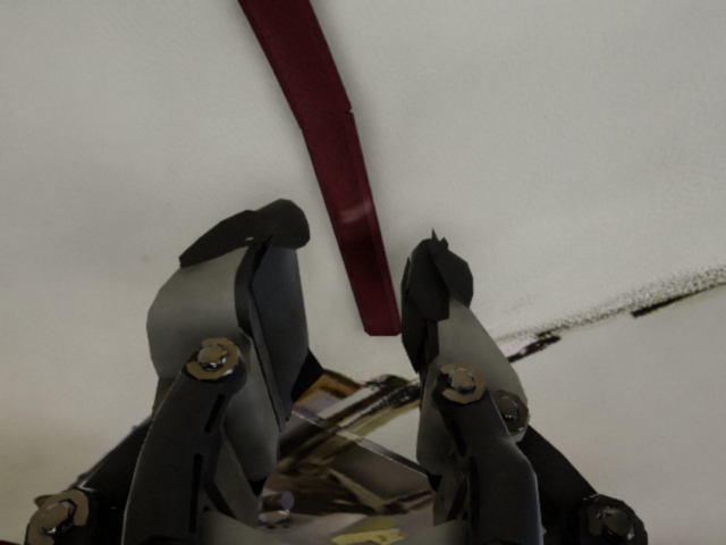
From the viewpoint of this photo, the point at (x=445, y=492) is 8.1 cm away.
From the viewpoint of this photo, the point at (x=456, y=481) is 7.0 cm away.
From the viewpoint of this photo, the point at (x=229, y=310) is 8.3 cm away.
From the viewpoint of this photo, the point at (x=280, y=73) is 11.0 cm away.
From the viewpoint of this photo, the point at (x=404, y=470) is 24.7 cm away.
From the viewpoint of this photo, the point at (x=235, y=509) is 8.0 cm away.
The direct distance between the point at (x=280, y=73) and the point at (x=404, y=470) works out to 21.5 cm.
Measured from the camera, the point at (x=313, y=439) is 22.4 cm away.
